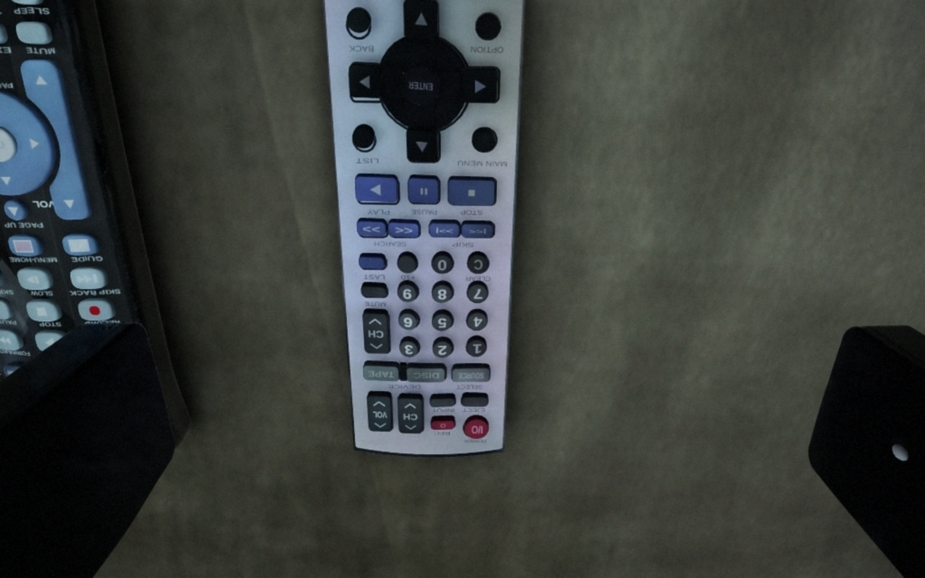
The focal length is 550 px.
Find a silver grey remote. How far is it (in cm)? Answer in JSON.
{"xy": [407, 76], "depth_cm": 13.9}
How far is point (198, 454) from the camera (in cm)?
20.2
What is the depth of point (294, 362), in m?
0.186
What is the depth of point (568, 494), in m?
0.210
